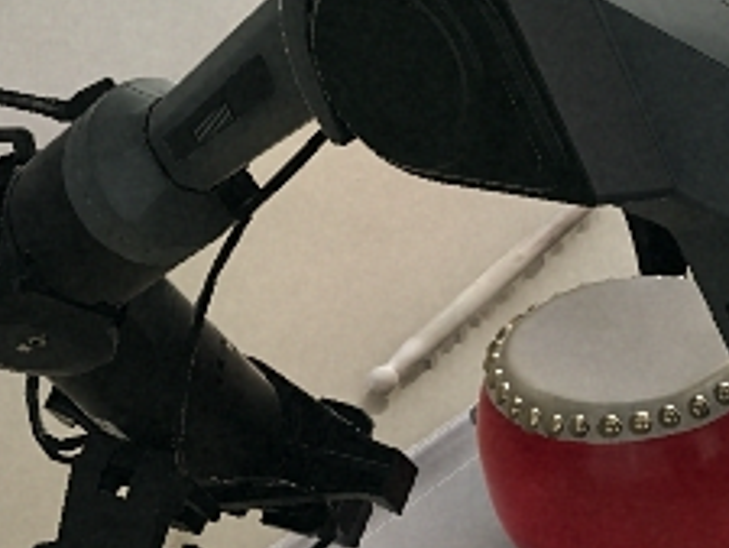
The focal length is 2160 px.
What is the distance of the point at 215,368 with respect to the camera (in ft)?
2.62

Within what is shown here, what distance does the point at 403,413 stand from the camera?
43.09 inches

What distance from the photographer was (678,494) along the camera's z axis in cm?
87.1

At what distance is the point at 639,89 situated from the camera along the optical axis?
0.50 m

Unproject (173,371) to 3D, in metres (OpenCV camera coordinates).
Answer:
(-0.069, 0.035, 0.774)

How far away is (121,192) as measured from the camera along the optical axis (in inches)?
25.56

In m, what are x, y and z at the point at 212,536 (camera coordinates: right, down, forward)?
(-0.072, 0.125, 1.024)

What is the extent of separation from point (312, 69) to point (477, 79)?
2.44 inches

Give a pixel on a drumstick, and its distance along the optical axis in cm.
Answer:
[507,264], 118.2 cm

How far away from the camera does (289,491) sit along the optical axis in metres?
0.83

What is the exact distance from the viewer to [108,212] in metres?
0.65

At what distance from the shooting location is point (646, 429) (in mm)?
865
